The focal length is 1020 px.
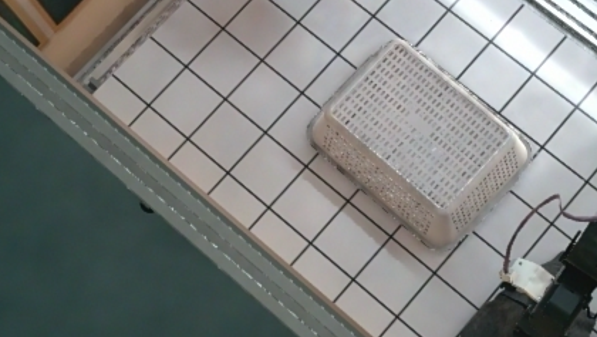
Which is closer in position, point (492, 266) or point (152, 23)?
point (492, 266)

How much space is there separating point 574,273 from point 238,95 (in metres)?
0.74

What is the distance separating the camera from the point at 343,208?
1.80 meters

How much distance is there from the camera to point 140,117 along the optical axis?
1.89 meters

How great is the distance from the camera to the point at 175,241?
2628 mm

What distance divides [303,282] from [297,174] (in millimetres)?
965

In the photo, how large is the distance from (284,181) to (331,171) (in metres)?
0.09

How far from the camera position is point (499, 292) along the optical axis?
1.73m

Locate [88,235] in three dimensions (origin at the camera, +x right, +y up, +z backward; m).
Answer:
(-0.537, -0.172, -2.656)

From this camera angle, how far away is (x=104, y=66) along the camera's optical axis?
1.98 meters

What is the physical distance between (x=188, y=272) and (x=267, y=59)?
0.87m

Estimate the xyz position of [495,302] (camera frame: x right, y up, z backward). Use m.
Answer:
(0.328, -0.223, -1.677)

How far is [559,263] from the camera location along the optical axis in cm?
170.7

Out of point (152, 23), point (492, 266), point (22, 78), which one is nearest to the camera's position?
point (22, 78)

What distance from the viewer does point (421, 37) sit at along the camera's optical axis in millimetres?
1883

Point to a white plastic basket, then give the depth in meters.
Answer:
(439,225), 1.705 meters

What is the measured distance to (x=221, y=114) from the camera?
1878 millimetres
